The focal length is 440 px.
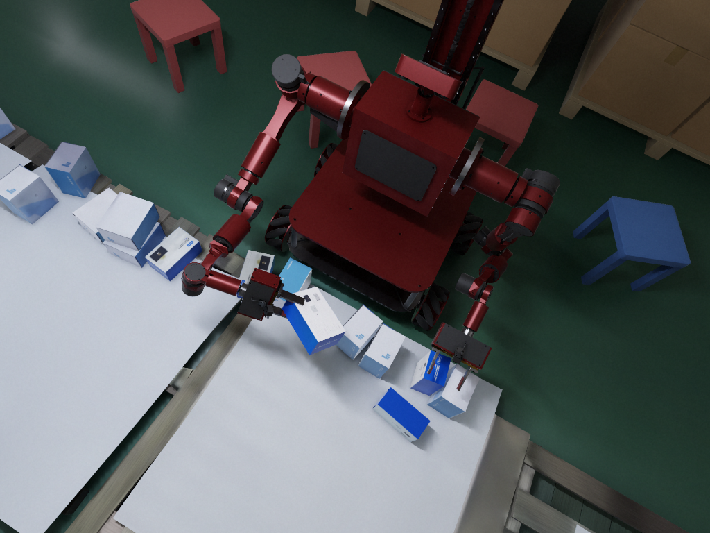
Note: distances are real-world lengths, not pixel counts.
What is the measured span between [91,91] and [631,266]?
2609mm

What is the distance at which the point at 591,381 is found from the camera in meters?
1.747

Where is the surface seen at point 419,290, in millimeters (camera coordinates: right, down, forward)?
(210, 78, 1430)

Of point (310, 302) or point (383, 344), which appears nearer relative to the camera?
point (310, 302)

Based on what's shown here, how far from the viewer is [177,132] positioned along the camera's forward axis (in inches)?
78.52

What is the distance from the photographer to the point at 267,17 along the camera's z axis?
243.4 cm

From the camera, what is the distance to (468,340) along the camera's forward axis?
4.320 ft

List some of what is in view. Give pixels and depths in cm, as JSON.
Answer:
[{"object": "white topped box", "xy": [75, 171], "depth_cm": 157.3}]

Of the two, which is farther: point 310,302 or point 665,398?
point 665,398

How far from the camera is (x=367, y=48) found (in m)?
2.436

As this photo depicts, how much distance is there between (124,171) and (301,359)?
3.689ft

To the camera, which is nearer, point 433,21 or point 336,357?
point 336,357

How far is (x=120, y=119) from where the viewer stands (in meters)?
1.981

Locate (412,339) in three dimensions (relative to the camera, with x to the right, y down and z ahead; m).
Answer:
(0.223, 0.282, 1.717)

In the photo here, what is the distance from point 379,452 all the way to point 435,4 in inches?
87.73

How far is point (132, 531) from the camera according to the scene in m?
1.241

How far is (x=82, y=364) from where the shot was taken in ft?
4.638

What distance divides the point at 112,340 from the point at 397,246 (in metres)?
0.997
